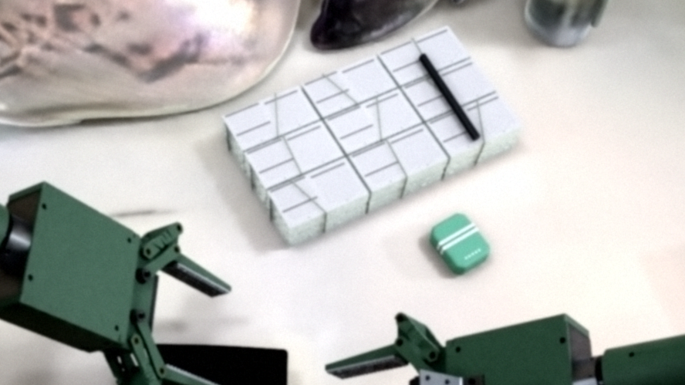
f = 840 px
**To pick up the green charging case, how wide is it across? Use mm. Reply in plain English.**
Just about 44 millimetres.

**Find the depth of the green charging case. Use mm. Reply in plain English.**
About 815 millimetres.

